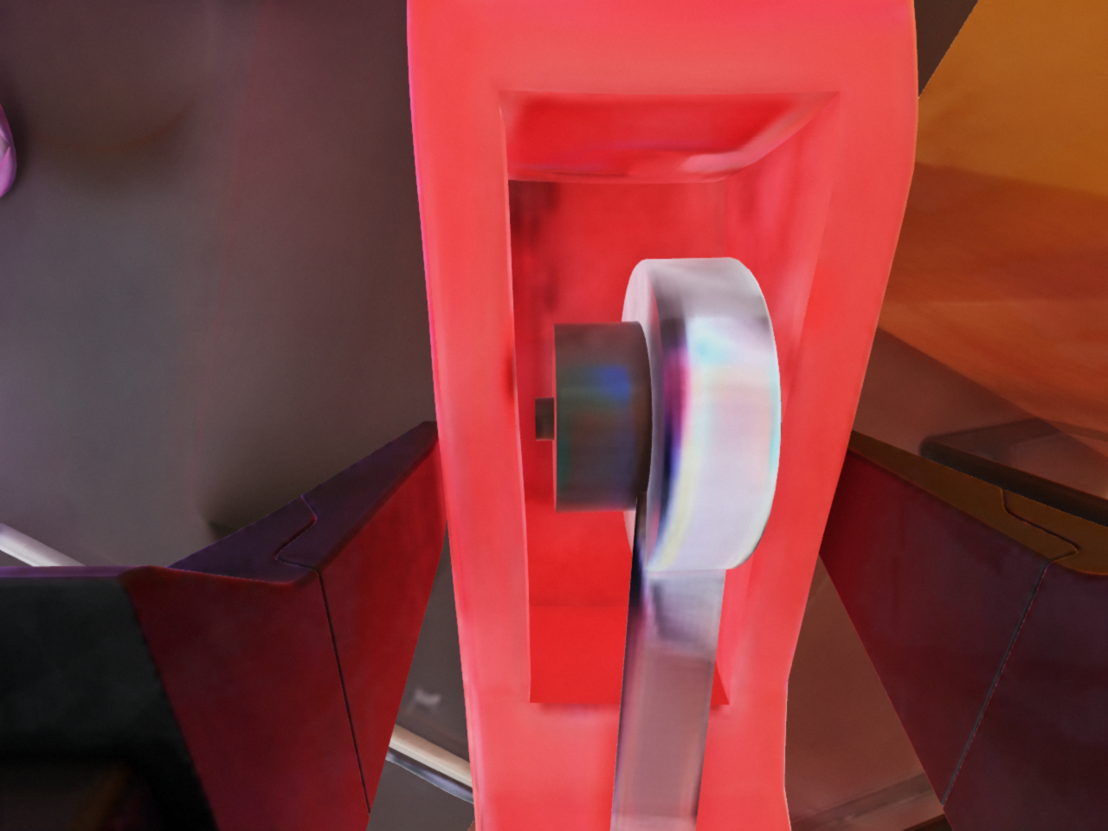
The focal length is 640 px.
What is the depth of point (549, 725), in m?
0.099
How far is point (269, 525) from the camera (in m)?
0.069
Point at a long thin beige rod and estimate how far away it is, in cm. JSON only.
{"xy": [448, 760], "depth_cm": 17.5}
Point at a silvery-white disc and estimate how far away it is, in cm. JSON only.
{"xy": [666, 416], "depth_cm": 6.7}
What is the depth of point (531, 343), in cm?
11.5
